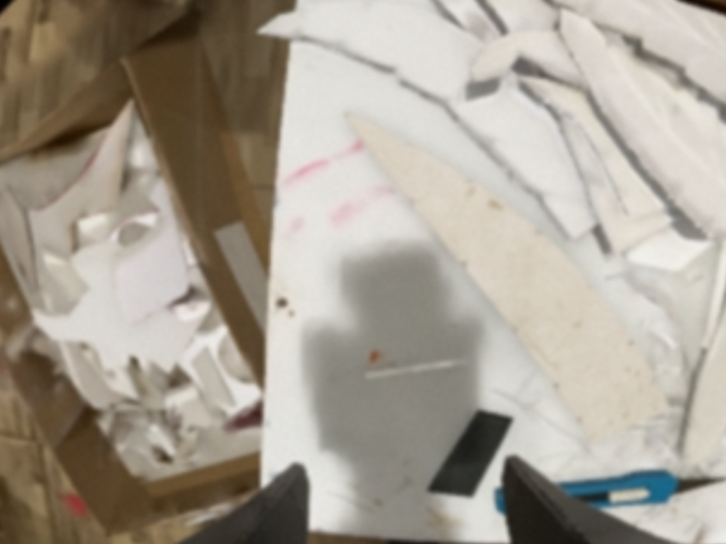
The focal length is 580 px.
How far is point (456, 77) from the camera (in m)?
0.325
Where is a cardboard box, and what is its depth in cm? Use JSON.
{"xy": [207, 202], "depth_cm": 68.9}
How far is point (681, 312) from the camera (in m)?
0.392
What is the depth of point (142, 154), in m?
0.635
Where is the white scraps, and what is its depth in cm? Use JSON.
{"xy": [44, 183], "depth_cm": 63.6}
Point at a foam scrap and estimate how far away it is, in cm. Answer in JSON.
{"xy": [156, 272], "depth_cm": 66.3}
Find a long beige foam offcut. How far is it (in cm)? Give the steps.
Location: (547, 322)
Edges: (477, 282), (542, 232)
Span in the image = √((542 − 477)² + (282 − 232)²) = 82 px
True span ≈ 5.4 cm
Distance = focal length × true span / span in the image = 580 × 5.4 / 82 = 38.2 cm
